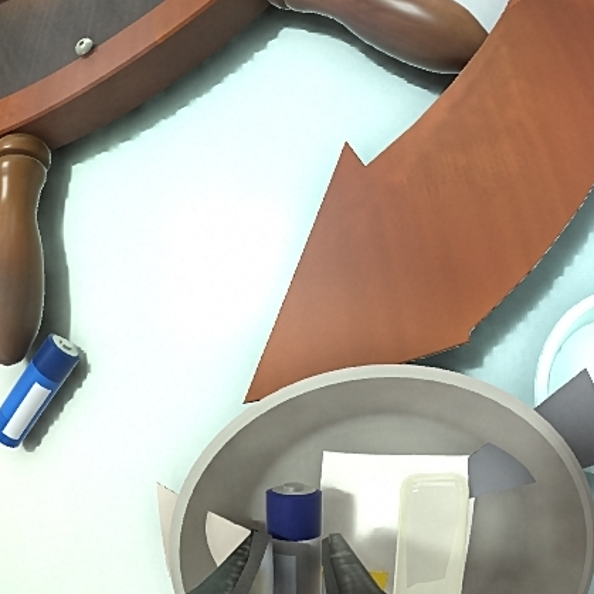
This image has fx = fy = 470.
Depth reading at point x=404, y=357 (centimetres)? Return JSON. Answer: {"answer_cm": 11.6}
How far does point x=399, y=268 lie from the point of view of this shot (centimetres)? Return JSON. Answer: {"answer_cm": 12.0}
Quick check: how far is point x=370, y=315 from point x=389, y=315 (centimetres)? Return JSON. Answer: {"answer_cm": 0.5}
Could you estimate how far point x=370, y=315 is from the camera (centimetres)? Return JSON. Answer: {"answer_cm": 12.0}
I need to know which is nearer the camera, point x=207, y=581 or point x=423, y=165. Return JSON. Answer: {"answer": "point x=207, y=581"}
How far from the camera would you say point x=265, y=376 is (centimetres)? Return JSON. Answer: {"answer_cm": 12.2}
Give an estimate of the distance between point x=423, y=165 and point x=207, y=581. [centimetres] Return JSON. Answer: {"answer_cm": 11.2}
Let me know whether point x=389, y=315 is farther from the camera than 20 centimeters. Return JSON. Answer: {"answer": false}
